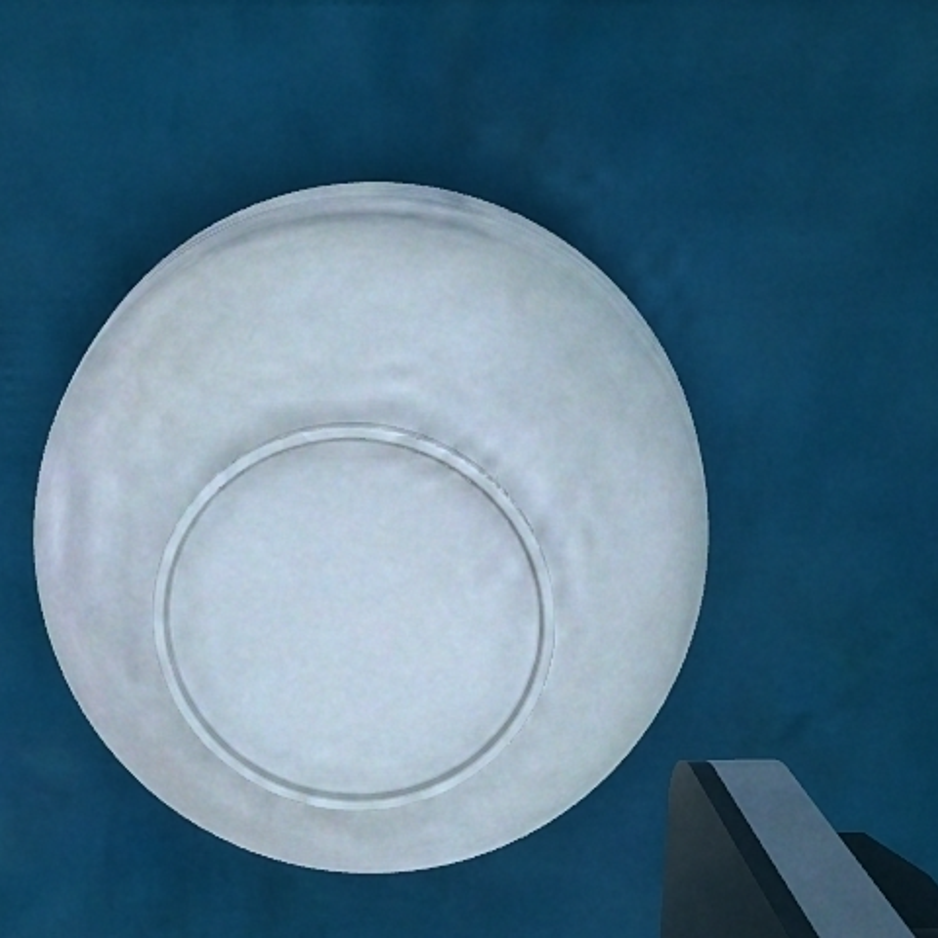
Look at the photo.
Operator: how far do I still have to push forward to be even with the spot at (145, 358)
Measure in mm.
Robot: That'd be 77 millimeters.
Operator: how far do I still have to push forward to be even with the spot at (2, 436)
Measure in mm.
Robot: That'd be 121 millimeters.
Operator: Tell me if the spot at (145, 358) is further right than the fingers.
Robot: No
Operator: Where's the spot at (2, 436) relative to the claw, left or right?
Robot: Left!
